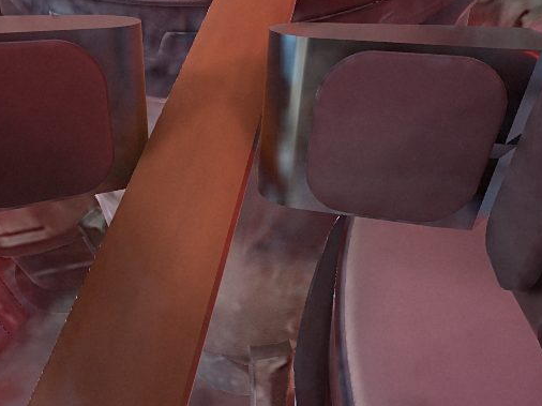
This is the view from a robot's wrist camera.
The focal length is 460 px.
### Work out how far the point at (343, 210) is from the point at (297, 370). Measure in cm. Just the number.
11.0

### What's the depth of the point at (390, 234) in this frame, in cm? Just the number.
17.2

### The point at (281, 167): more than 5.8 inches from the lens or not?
No.

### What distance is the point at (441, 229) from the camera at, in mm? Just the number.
173

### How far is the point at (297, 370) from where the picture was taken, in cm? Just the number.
18.4

